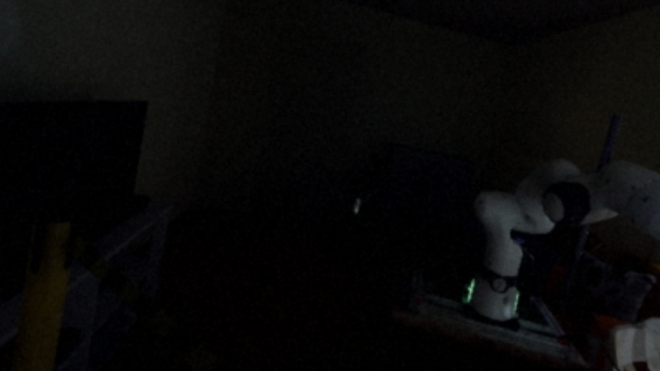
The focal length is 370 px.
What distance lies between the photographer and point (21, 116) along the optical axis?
1.096 meters

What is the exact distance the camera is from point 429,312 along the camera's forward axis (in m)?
1.191

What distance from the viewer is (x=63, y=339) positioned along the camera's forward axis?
4.628 feet

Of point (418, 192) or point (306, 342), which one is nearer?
point (418, 192)

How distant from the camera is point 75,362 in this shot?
1541mm

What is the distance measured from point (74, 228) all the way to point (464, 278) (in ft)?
4.235

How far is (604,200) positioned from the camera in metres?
0.725

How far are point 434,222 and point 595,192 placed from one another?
80.1cm

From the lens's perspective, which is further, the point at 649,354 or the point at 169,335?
the point at 649,354

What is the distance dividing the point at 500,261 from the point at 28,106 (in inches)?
56.74

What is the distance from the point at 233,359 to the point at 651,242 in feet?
7.930

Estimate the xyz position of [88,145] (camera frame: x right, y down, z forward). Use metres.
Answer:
(-0.870, -0.158, 1.465)

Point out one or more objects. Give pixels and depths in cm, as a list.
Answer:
- yellow post (47, 262): 74.2 cm

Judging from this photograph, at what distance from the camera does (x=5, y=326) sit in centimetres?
103.5

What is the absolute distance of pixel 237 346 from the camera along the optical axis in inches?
81.85

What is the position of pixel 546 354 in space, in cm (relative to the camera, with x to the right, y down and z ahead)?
(67.4, 51.2, 111.3)

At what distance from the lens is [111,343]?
1.703 m

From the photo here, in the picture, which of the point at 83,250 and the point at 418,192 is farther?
the point at 418,192
